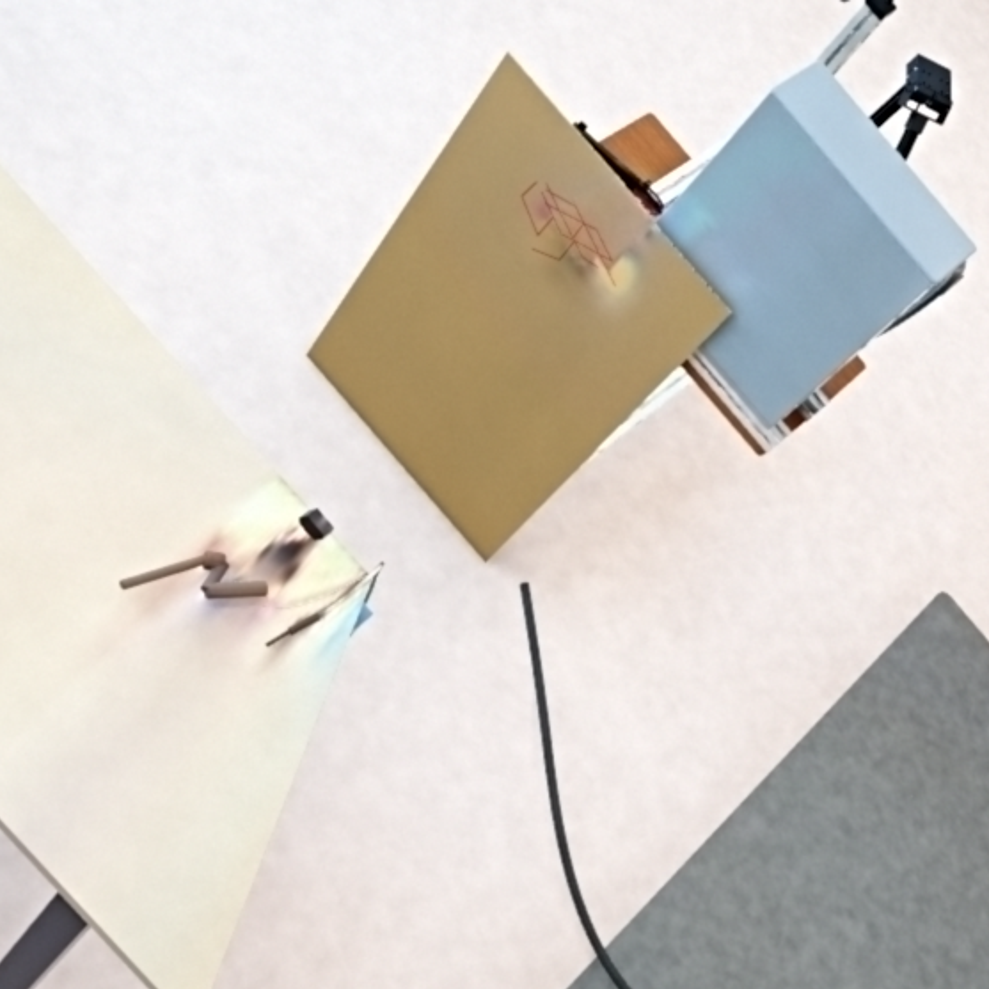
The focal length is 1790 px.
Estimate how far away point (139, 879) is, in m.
2.150
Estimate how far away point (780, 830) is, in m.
3.592
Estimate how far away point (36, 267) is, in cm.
240.5
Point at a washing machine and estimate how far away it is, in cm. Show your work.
Pixel: (822, 219)
Edge pixels: (715, 152), (873, 340)
Size in the image = sqrt((873 - 715)^2 + (340 - 152)^2) = 246 px
True size ≈ 36.6 cm
Depth = focal length * true size / size in the image = 1790 * 36.6 / 246 = 266.3 cm
